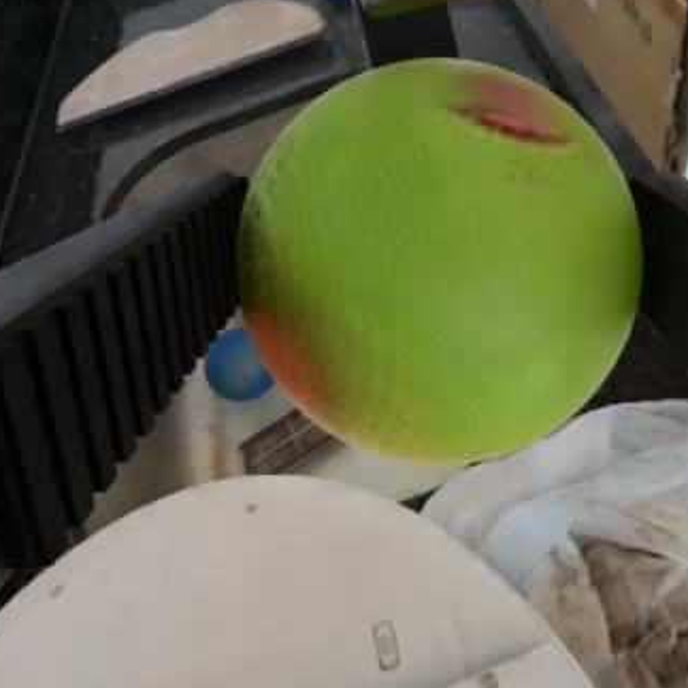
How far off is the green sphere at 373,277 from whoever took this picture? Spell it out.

sixty-nine millimetres

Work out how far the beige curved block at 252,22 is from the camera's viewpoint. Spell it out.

five hundred forty-four millimetres

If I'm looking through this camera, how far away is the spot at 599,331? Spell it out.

seventy-four millimetres

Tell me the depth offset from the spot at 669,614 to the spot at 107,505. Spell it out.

one hundred ninety-two millimetres

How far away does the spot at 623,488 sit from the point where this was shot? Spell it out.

two hundred forty-five millimetres

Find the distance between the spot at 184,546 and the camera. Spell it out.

three hundred four millimetres

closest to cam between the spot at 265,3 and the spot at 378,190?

the spot at 378,190

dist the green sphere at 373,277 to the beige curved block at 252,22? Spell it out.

five hundred eighty-six millimetres

